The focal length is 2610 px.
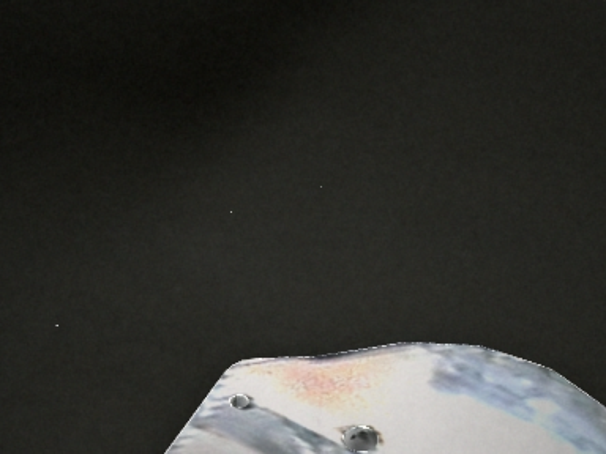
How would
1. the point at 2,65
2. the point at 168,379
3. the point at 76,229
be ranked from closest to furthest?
the point at 168,379 → the point at 76,229 → the point at 2,65

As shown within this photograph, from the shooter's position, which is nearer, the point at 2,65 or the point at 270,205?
the point at 270,205

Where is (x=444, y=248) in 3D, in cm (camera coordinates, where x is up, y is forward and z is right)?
(-0.8, 102.9, 5.6)

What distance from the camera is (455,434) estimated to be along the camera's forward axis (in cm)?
92.4

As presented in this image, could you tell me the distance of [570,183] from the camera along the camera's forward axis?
1061 millimetres

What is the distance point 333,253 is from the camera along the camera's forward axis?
102.6 cm

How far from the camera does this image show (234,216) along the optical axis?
3.417 ft

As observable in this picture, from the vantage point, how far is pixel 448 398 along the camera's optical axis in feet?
3.08

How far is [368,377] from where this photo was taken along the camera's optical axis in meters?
0.94

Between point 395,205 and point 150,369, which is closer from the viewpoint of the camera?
point 150,369

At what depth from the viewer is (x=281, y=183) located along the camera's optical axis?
3.471 feet

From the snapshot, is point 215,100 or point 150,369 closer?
point 150,369

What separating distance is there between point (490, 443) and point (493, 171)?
0.18 metres

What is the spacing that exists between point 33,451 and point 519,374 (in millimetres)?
178

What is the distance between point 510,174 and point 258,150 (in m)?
0.10

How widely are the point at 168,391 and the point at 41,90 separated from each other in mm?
192

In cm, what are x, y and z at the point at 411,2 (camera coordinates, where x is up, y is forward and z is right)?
(10.0, 115.6, 4.8)

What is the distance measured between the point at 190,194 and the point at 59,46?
0.380 feet

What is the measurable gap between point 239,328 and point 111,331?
0.05 m

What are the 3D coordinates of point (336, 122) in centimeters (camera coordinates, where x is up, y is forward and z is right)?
(4.4, 108.9, 1.4)

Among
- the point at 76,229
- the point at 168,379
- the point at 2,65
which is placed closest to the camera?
the point at 168,379

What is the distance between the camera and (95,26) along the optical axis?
3.735 feet

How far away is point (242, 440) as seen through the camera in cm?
92.0
